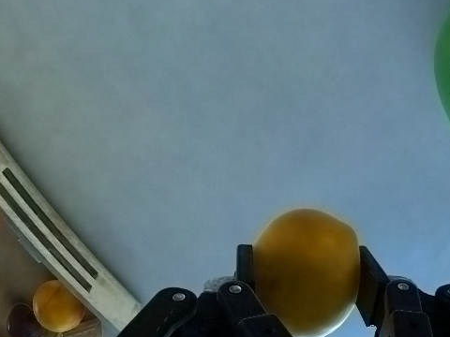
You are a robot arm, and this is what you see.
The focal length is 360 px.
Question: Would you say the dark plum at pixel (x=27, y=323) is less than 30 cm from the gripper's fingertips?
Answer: no

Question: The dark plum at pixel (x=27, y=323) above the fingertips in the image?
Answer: no

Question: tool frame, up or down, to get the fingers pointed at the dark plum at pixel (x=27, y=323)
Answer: down

